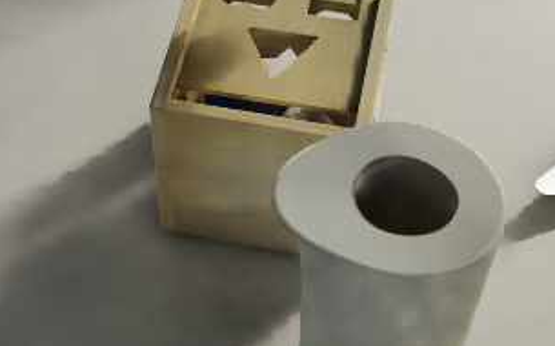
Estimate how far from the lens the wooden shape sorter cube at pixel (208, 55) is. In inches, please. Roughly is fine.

From the viewpoint of this photo, the wooden shape sorter cube at pixel (208, 55) is 31 in away.

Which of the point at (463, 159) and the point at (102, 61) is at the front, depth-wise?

The nearer to the camera, of the point at (463, 159) and the point at (102, 61), is the point at (463, 159).

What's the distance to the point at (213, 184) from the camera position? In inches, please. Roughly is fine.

The distance from the camera to the point at (213, 184) comes out to 32 in.

